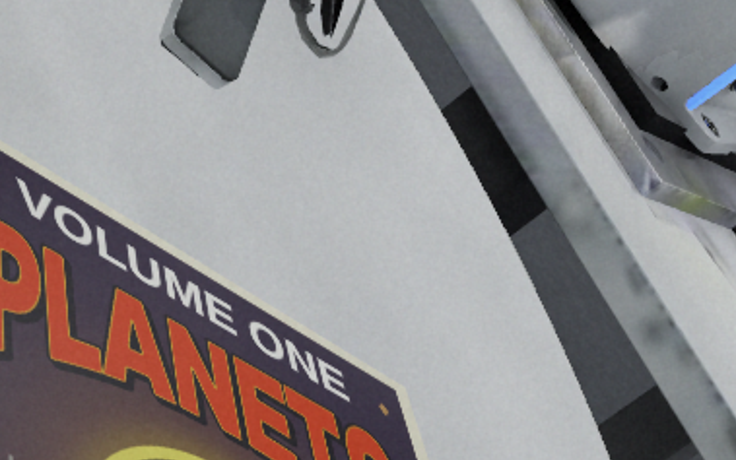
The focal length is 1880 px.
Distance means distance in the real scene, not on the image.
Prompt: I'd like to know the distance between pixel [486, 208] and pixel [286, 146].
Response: Straight line: 6.7 in.

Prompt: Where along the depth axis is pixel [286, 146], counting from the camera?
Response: Looks like 27.9 in.

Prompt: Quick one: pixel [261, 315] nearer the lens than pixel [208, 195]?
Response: yes

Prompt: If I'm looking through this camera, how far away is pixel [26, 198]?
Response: It's about 13.6 in away.

